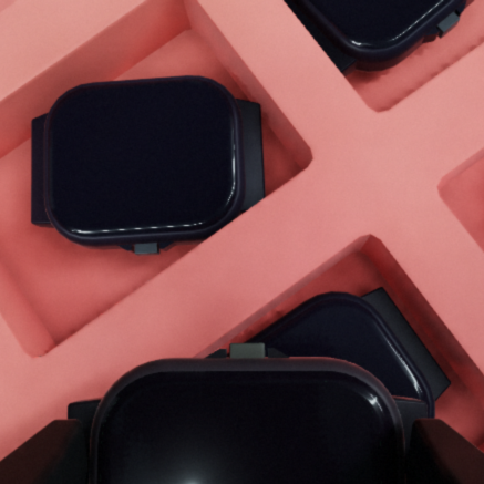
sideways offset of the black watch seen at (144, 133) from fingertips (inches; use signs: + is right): -1.0
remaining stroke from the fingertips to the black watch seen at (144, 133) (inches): 3.0
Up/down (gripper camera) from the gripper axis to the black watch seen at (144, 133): up
